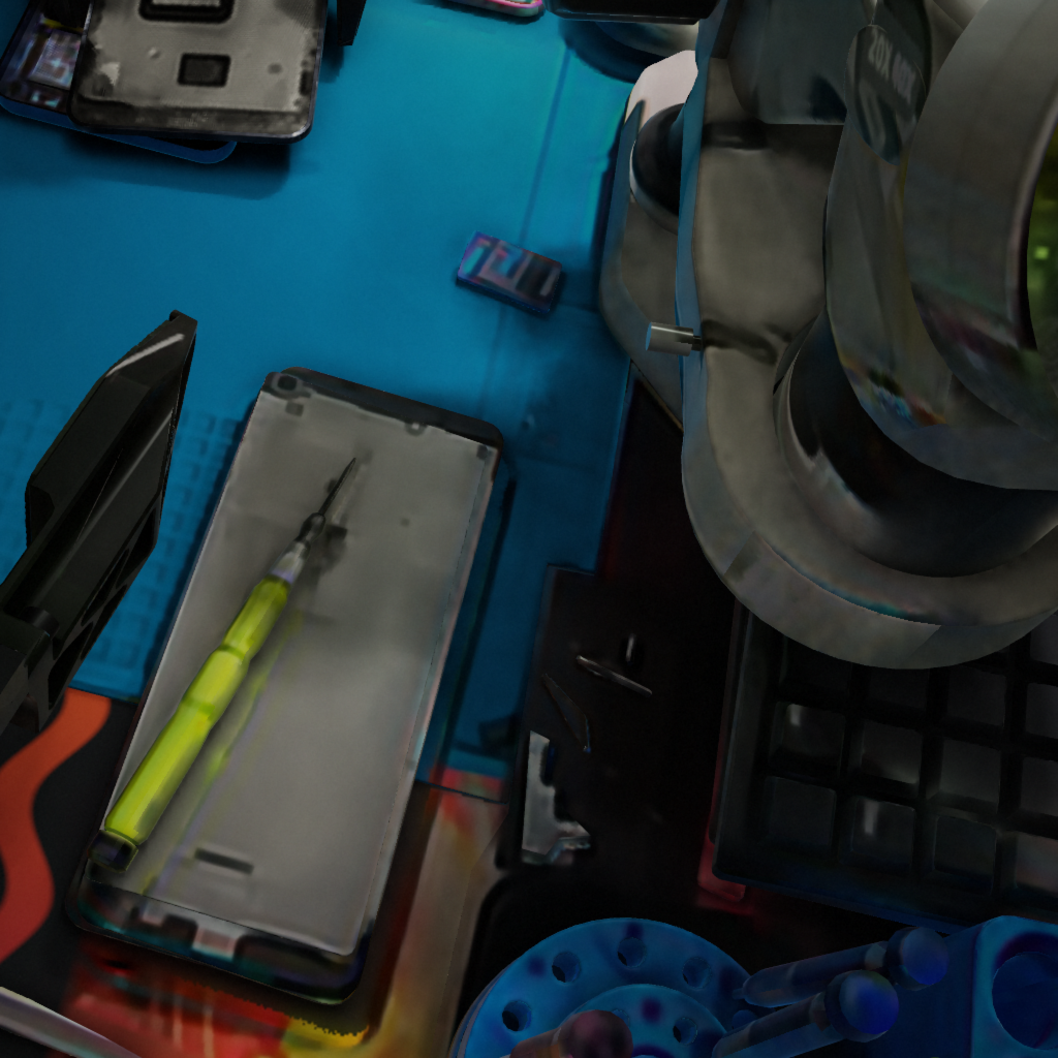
[INFO] closer: the small dark rectangular chip near (492, 267) or the lime green screwdriver near (201, 699): The lime green screwdriver.
[INFO] the lime green screwdriver near (201, 699) grip opening: 1.0 cm.
[INFO] longest extent of the small dark rectangular chip near (492, 267): 3.0 cm.
